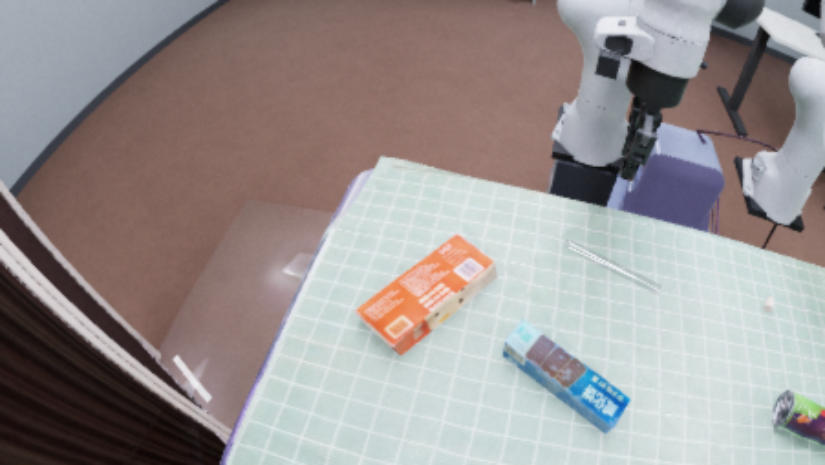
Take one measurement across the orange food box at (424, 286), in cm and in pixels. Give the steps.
Physical size ≈ 9.6 cm
Endpoints: (410, 269), (447, 316)
Size in pixels = √((447 − 410)² + (316 − 269)²) = 60 px
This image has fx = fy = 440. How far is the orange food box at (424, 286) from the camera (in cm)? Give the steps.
Depth = focal length × physical size ÷ size in pixels = 440 × 9.6 ÷ 60 = 70.4 cm
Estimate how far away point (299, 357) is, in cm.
66.3
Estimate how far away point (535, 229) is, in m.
0.81
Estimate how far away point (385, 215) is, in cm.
83.0
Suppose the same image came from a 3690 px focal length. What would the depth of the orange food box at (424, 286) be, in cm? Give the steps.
Depth = focal length × physical size ÷ size in pixels = 3690 × 9.6 ÷ 60 = 590.4 cm
